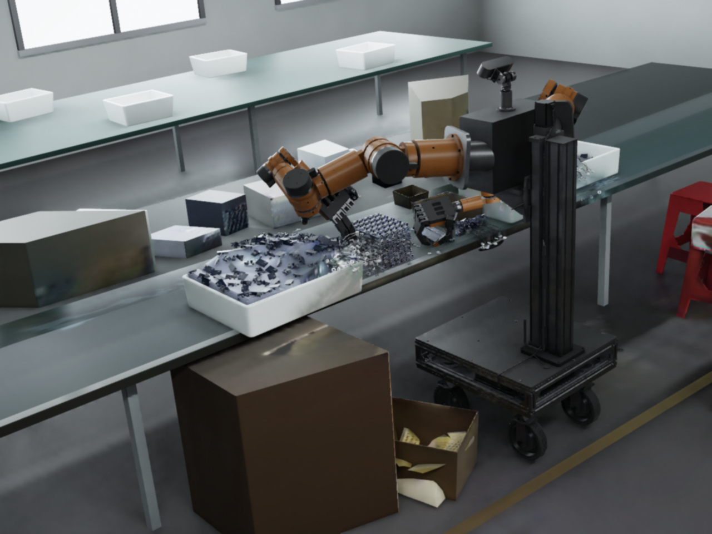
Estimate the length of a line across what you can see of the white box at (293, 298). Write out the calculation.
Physical span ≈ 59.0 cm
Edges: (191, 308), (355, 293)
Span in pixels = √((355 - 191)² + (308 - 293)²) = 165 px
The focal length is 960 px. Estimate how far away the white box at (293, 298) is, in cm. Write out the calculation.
Depth = focal length · physical span / span in pixels = 960 · 59.0 / 165 = 343.3 cm
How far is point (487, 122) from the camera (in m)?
3.357
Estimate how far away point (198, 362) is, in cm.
325.6
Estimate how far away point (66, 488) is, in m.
3.774
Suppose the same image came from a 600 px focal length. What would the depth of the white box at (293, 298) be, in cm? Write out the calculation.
Depth = focal length · physical span / span in pixels = 600 · 59.0 / 165 = 214.5 cm
